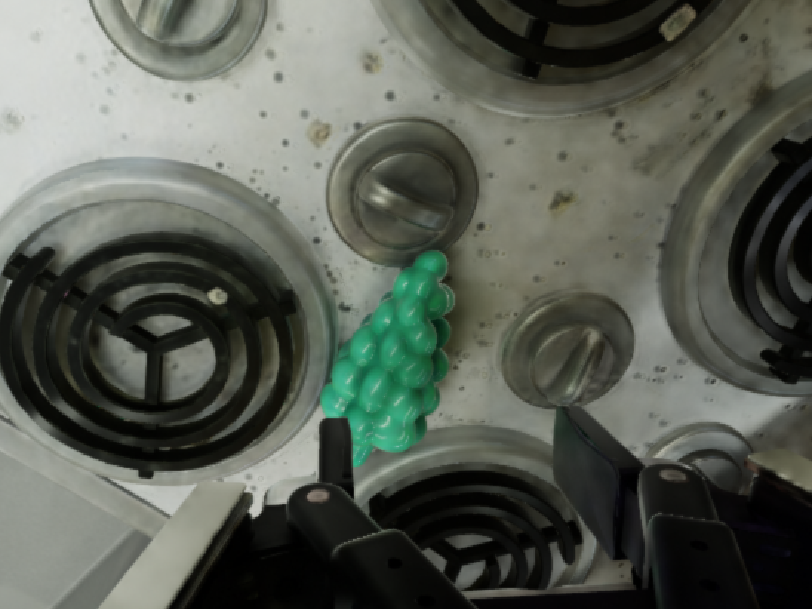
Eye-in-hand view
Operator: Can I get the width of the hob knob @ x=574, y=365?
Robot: approx. 3.4 centimeters
